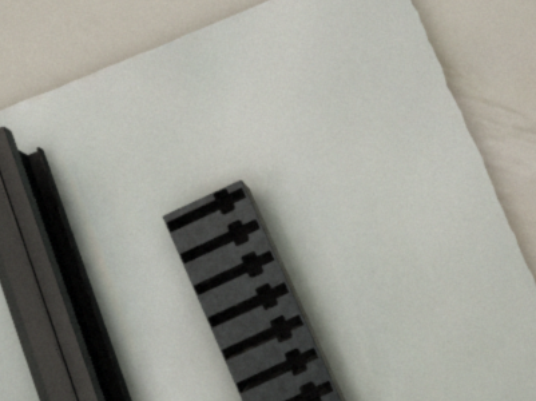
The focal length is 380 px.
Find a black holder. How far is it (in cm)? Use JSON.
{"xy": [250, 316], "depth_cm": 16.0}
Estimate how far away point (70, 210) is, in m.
0.183
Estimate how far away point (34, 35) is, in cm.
20.5
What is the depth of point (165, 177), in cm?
18.2
